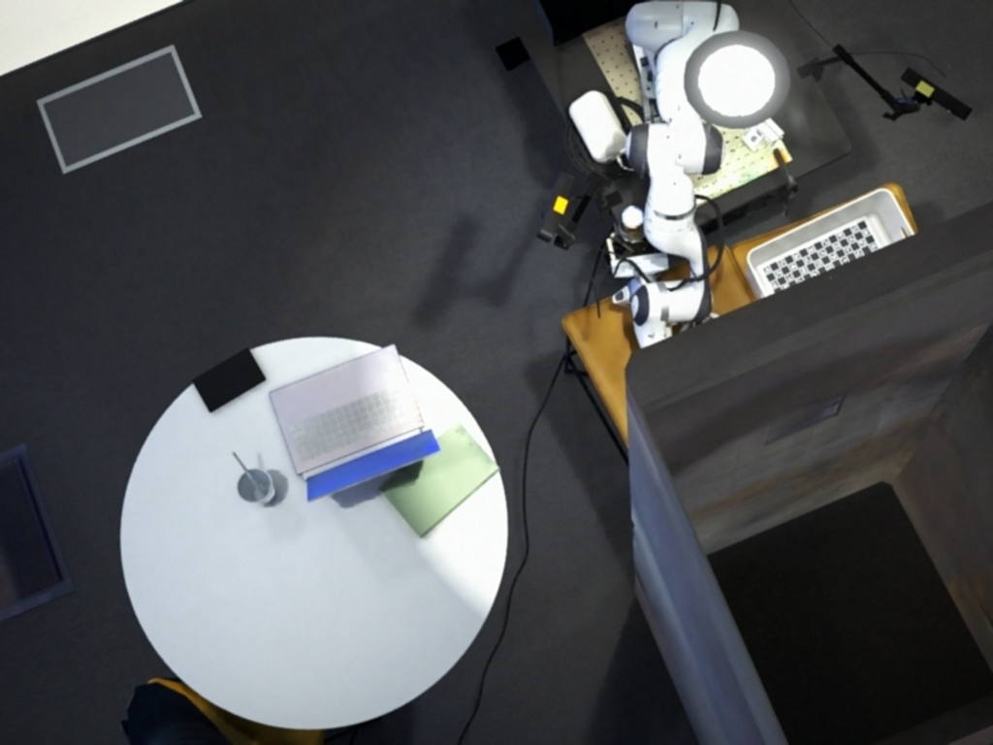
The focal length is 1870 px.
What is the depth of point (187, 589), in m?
4.20
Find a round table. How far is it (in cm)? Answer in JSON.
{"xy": [227, 569], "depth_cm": 420.4}
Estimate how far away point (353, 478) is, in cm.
405.4
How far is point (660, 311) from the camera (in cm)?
431.4
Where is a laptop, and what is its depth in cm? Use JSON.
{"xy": [373, 404], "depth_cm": 423.7}
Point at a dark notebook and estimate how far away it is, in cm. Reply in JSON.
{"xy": [221, 390], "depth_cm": 428.4}
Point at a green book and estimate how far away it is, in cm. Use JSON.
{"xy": [437, 479], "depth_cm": 416.9}
